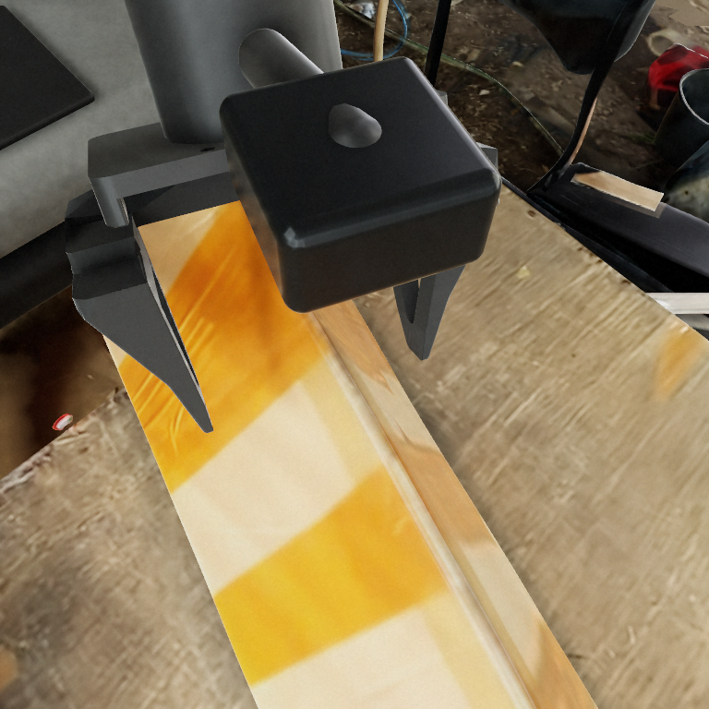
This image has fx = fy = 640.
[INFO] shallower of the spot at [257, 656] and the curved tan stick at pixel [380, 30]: The spot at [257, 656].
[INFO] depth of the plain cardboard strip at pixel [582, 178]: 27 in.
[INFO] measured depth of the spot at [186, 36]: 6 in.
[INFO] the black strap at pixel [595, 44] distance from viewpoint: 21 in.
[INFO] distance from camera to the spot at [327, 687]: 10 in.
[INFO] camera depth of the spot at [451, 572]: 8 in.
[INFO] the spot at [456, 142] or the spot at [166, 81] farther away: The spot at [166, 81].
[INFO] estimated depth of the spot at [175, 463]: 12 in.
